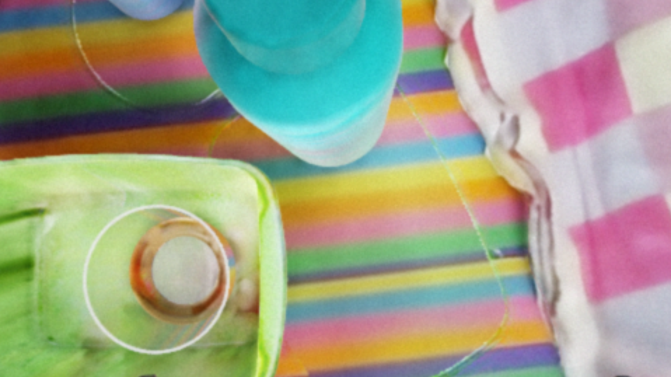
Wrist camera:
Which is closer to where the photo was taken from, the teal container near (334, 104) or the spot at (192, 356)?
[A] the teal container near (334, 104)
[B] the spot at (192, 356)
[A] the teal container near (334, 104)
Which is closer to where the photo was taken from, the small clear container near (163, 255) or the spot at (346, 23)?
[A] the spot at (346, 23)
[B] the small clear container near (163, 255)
[A] the spot at (346, 23)
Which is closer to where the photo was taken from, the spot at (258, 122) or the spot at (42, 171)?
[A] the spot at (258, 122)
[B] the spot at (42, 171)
[A] the spot at (258, 122)
